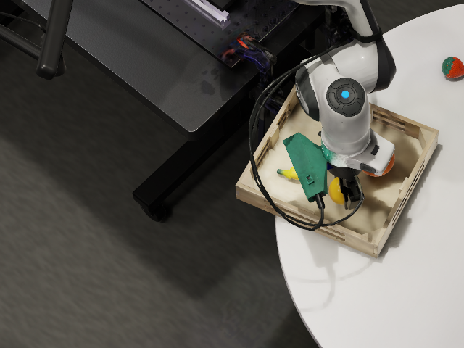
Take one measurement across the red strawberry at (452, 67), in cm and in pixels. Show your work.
Real size ≈ 4.3 cm
Edges: (452, 56), (452, 78)
Apparent size = 78 - 56 = 22 px
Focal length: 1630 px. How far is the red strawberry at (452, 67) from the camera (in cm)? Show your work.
Distance from the camera = focal length * real size / apparent size = 1630 * 4.3 / 22 = 318.6 cm
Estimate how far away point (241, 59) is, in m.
3.29
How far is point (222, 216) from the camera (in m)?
4.00
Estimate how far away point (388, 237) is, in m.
3.11
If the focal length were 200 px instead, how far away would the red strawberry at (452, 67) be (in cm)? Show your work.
Distance from the camera = focal length * real size / apparent size = 200 * 4.3 / 22 = 39.1 cm
